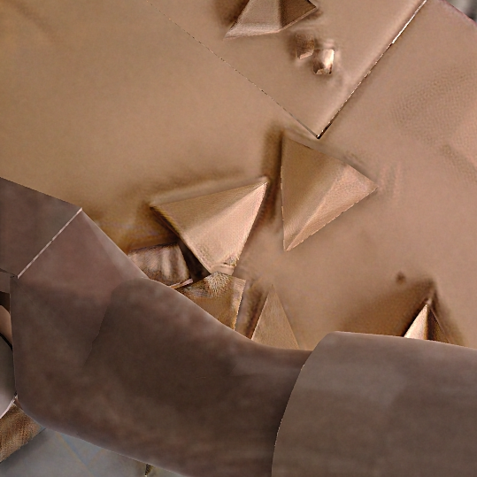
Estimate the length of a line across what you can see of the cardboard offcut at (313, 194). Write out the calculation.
Physical span: about 4.5 cm
Edges: (281, 148), (332, 220)
Apparent span = sqrt((332 - 281)^2 + (220 - 148)^2) = 88 px
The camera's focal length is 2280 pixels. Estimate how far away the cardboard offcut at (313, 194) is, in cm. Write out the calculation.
Distance from the camera = focal length * physical span / apparent span = 2280 * 4.5 / 88 = 116.6 cm
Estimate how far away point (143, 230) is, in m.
1.127
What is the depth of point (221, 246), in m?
1.124
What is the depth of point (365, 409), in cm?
83.7
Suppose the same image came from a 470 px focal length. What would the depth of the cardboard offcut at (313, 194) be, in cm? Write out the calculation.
Distance from the camera = focal length * physical span / apparent span = 470 * 4.5 / 88 = 24.0 cm
